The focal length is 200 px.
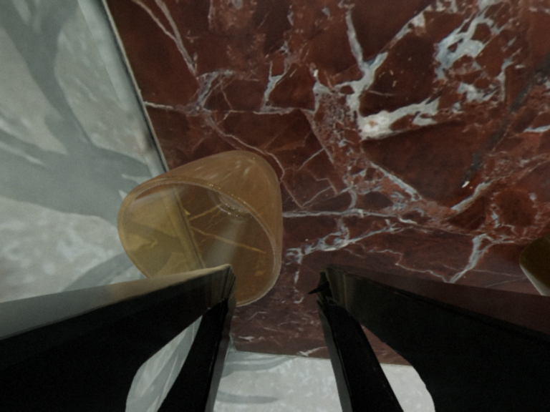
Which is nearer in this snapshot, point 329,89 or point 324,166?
point 329,89

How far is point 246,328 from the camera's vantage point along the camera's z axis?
0.294 meters

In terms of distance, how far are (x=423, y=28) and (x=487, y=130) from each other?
0.265 feet

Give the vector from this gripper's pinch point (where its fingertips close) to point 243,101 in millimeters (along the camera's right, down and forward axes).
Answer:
(-24, -109, 66)

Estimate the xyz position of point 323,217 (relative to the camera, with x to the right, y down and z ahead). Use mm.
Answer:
(45, 11, 189)

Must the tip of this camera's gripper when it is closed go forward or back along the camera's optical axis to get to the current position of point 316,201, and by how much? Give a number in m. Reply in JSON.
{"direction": "forward", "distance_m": 0.097}

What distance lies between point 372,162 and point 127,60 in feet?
0.641

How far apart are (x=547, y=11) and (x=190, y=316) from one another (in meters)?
0.218

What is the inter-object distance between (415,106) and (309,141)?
0.073 meters

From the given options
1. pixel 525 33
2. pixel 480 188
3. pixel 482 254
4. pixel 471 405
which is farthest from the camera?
pixel 482 254

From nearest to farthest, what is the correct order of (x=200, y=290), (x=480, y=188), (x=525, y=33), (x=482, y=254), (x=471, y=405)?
(x=471, y=405)
(x=200, y=290)
(x=525, y=33)
(x=480, y=188)
(x=482, y=254)

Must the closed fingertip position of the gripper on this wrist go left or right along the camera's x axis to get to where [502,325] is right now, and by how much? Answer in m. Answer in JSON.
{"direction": "right", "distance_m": 0.019}

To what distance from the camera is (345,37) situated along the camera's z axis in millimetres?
125

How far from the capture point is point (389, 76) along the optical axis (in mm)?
131

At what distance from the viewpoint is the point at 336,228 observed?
0.632 feet

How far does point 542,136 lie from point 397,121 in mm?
94

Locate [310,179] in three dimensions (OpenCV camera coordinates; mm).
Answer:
(30, -22, 172)

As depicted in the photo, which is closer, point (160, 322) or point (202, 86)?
point (160, 322)

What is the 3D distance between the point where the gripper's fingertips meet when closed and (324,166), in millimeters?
111

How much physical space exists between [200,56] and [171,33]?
22mm

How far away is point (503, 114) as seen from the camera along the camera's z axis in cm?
13.3

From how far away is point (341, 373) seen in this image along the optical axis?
0.056 metres

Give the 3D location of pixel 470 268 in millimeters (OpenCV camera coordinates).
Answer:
(187, 60, 195)

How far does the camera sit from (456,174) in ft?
0.509

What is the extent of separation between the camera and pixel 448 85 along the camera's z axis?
0.425 feet

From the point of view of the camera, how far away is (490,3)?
0.362 ft
